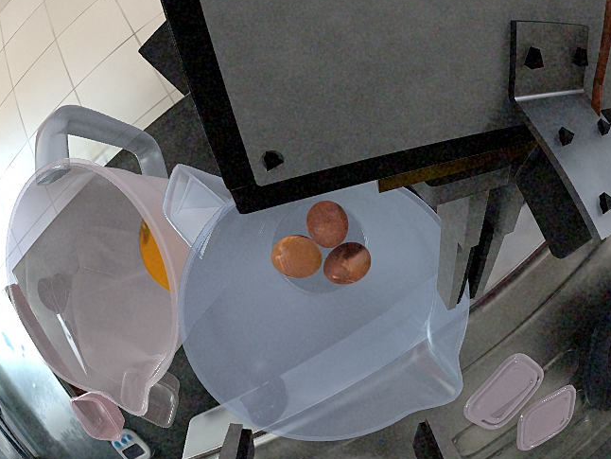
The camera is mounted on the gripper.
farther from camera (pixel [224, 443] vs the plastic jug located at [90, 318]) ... The plastic jug located at [90, 318]
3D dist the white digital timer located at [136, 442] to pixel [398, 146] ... 55.5 centimeters
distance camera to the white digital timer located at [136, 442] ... 38.4 centimeters
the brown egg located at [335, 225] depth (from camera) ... 29.9 centimeters
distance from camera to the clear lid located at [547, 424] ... 25.3 centimeters
